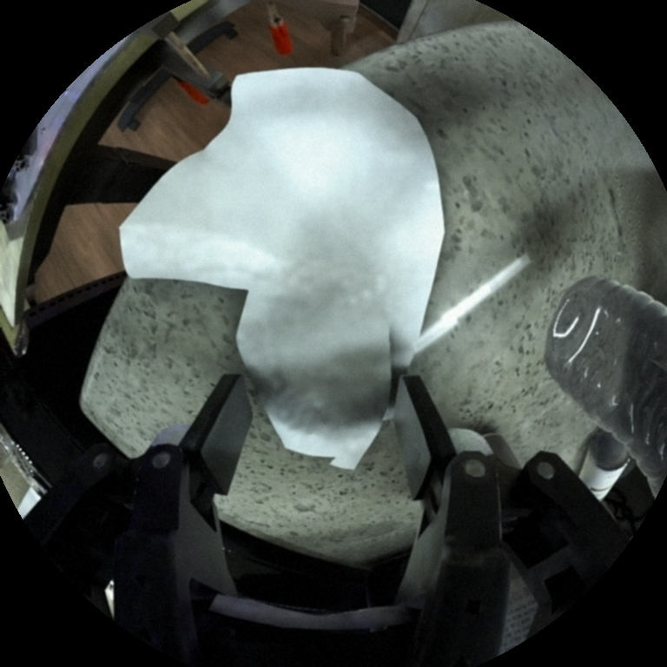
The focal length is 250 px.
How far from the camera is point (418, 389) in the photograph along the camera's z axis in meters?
0.07

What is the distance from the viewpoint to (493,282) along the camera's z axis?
0.08 meters

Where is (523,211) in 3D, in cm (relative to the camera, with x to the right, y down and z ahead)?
(7.3, -4.7, 6.9)

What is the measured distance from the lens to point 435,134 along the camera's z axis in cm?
6.0

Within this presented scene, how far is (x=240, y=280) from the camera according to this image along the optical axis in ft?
0.21

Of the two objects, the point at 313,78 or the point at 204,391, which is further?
the point at 204,391

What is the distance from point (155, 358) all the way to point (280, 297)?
0.07 meters

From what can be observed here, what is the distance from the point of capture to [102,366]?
0.10m

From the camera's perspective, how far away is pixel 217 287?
0.08m

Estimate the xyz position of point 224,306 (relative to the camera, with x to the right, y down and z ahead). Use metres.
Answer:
(-0.039, -0.010, 0.084)

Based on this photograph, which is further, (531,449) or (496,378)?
(531,449)

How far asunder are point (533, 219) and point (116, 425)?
252 millimetres

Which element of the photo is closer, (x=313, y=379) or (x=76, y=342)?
(x=313, y=379)

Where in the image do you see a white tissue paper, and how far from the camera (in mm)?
(310, 223), 57 mm

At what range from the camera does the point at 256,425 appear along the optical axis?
10.7 centimetres

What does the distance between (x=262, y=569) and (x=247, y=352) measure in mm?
226

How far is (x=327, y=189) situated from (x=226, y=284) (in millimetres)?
40

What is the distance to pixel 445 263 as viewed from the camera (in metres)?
0.08
